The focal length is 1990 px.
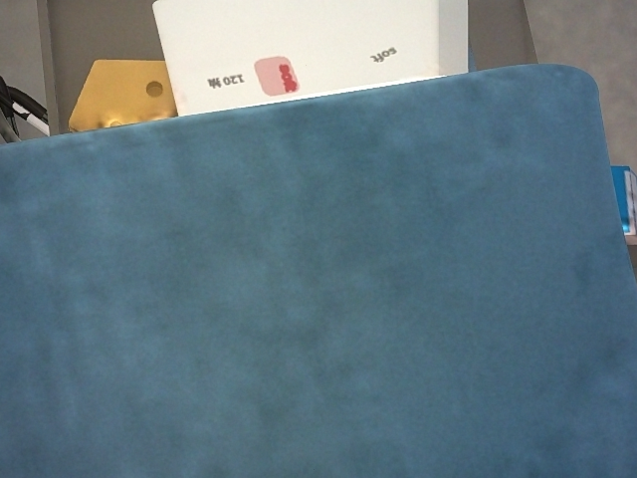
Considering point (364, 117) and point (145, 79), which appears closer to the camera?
point (364, 117)

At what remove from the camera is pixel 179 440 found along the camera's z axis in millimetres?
640

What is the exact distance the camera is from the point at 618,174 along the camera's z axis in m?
1.216

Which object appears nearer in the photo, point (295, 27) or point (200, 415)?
point (200, 415)

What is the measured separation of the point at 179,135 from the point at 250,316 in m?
0.067

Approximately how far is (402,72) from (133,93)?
0.166 m

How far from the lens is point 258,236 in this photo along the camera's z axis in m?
0.660

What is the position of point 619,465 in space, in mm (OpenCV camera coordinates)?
(97, 73, 644)

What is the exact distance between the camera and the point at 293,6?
46.45 inches

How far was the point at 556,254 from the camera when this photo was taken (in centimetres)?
66.3

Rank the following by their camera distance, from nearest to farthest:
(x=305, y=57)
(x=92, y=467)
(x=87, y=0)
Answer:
1. (x=92, y=467)
2. (x=305, y=57)
3. (x=87, y=0)

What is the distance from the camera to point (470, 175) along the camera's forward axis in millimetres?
670

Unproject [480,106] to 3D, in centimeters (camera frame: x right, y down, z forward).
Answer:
(5.5, -4.5, 67.7)

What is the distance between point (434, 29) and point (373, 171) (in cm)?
52.4

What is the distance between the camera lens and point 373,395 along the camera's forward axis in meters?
0.647

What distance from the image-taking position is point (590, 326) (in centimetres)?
65.7

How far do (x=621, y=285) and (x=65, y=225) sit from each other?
186 millimetres

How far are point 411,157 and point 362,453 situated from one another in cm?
10.2

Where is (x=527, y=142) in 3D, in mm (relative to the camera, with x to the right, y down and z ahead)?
(71, -33, 674)

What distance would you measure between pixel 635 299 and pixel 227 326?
0.136 metres

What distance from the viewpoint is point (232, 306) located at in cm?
65.3

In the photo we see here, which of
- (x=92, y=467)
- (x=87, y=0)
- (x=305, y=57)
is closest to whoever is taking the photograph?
(x=92, y=467)

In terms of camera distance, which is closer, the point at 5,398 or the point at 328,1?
the point at 5,398
